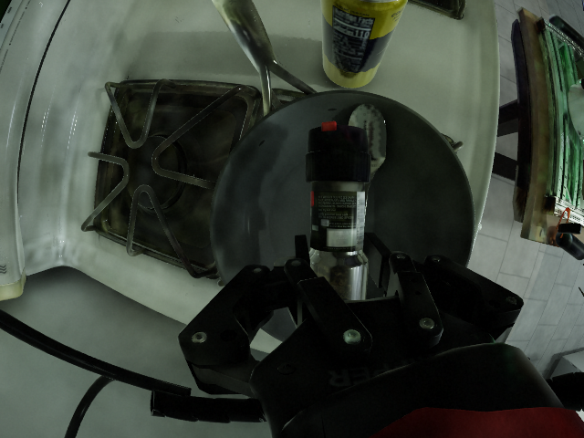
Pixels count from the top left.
* **the jar located at column 330, row 146 z distance from camera (inches):** 5.4
* **larger camera distance the spot at pixel column 478, row 262 or the spot at pixel column 126, row 65:** spot at pixel column 478, row 262
* **nearer item, the stove burner grate located at column 257, row 94 vs the spot at pixel column 120, row 196:** stove burner grate located at column 257, row 94
* **the spot at pixel column 137, row 87 observed depth (inches):** 10.5
* **nearer of the spot at pixel column 416, row 150 and the spot at pixel column 398, row 94:** spot at pixel column 416, row 150
* **range to the spot at pixel column 119, row 345 (inches):** 9.4
